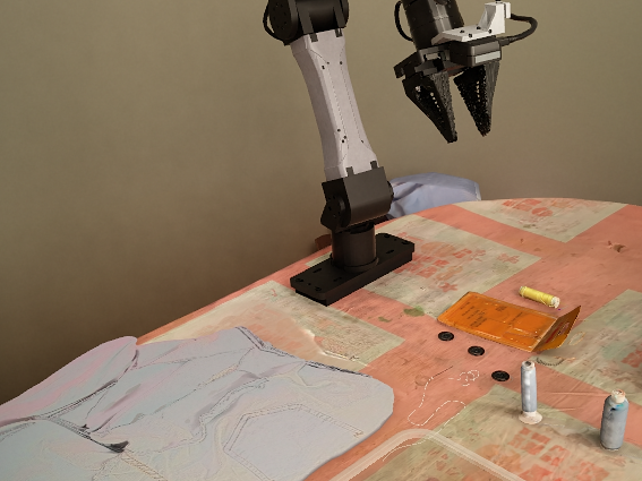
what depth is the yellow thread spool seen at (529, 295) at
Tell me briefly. Roughly 1.220m.
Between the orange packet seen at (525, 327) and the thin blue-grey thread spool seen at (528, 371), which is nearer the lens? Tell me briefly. The thin blue-grey thread spool is the nearer one.
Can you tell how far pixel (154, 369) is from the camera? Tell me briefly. It's about 1.117m away.
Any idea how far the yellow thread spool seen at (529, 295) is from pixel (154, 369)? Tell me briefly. Roughly 0.502m.
